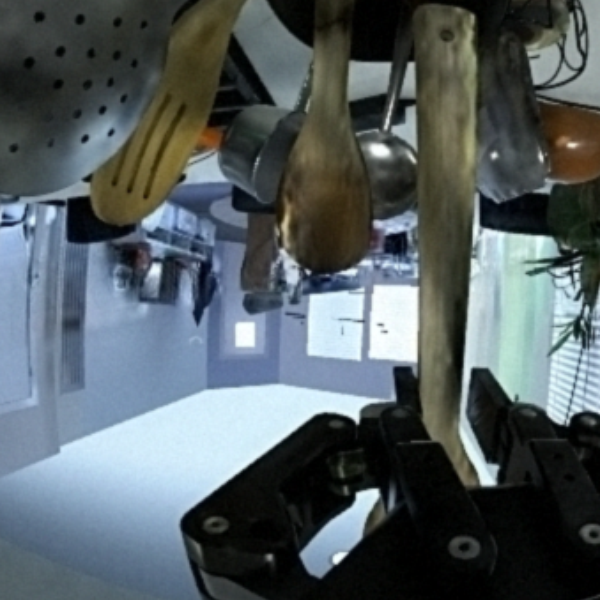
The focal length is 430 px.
* **the light wooden spatula at (x=450, y=184) distance to camera:** 153 millimeters
* **depth margin the point at (x=250, y=188) over the point at (x=183, y=62):** 98 millimeters
* **camera distance difference the point at (x=489, y=507) vs the point at (x=563, y=586):** 25 millimeters
* **depth at the point at (x=64, y=92):** 111 millimeters
* **the wooden spoon at (x=340, y=204) farther than the point at (x=429, y=57) by:** 109 millimeters
* **estimated depth of the point at (x=453, y=402):** 156 millimeters
